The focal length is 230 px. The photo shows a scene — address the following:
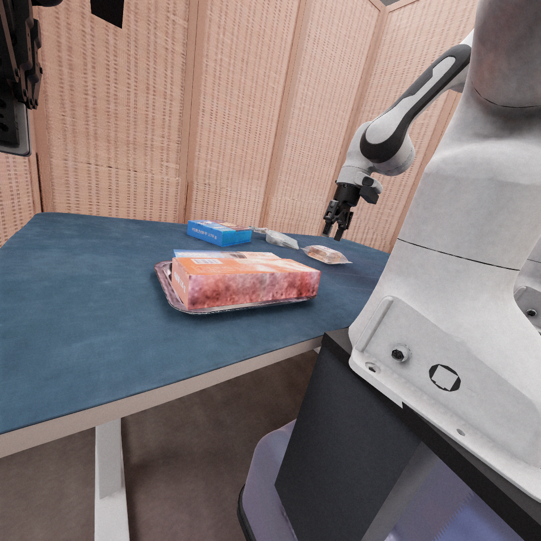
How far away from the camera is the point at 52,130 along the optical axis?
78.0 centimetres

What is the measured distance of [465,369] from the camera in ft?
0.627

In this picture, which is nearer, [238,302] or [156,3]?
[238,302]

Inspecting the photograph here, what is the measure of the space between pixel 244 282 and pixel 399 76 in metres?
1.599

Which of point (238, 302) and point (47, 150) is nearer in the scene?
point (238, 302)

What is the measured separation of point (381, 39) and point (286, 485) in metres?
2.010

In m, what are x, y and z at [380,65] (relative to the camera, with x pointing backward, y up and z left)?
(-1.304, 1.184, -0.635)

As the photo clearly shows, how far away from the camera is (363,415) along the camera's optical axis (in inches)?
10.27

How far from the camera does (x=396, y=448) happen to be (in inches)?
8.96

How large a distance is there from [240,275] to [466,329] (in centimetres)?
23.8

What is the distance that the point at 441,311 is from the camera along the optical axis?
0.208 metres

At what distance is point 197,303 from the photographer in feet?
0.907

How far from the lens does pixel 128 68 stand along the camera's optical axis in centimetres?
82.1

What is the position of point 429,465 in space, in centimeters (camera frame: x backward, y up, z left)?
(-29.3, -25.2, -20.6)

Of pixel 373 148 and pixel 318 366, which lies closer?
pixel 318 366

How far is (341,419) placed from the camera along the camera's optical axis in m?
0.288
